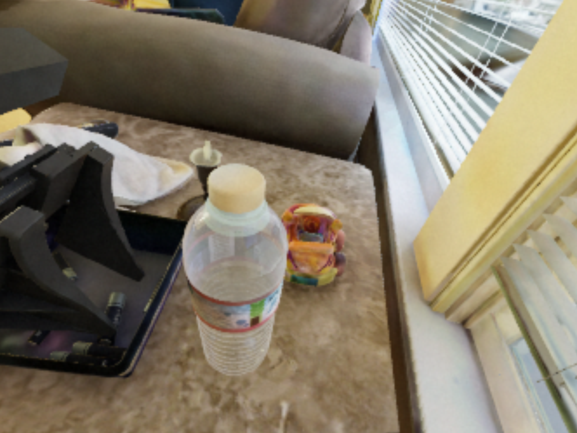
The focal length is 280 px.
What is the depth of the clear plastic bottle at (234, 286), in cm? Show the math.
Physical size ~ 5.6 cm
Edge pixels: (188, 286), (281, 288)
Apparent size = sqrt((281 - 188)**2 + (288 - 286)**2) = 93 px
Depth = focal length * physical size / apparent size = 280 * 5.6 / 93 = 16.9 cm
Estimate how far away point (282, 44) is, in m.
0.538
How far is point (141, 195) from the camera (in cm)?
38.8
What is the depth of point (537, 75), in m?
0.278
